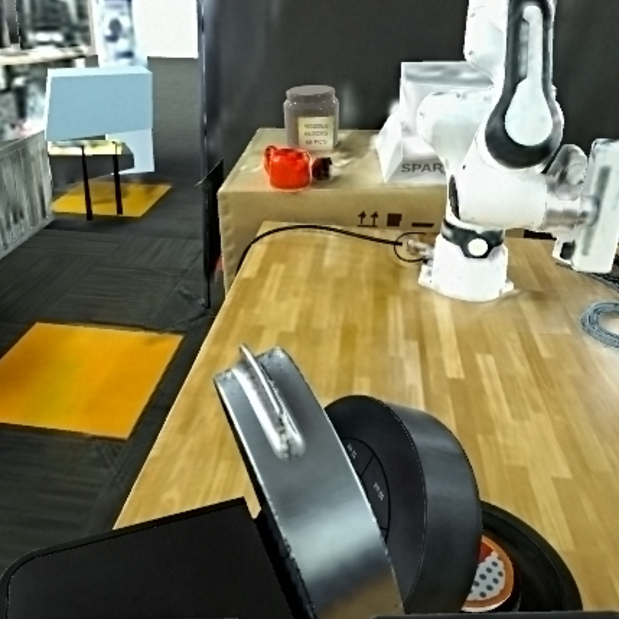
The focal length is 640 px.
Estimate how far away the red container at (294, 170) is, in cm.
171.3
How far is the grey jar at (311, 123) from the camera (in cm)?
199.0
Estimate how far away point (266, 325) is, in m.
1.14
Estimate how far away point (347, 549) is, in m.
0.23
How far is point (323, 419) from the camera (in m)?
0.24
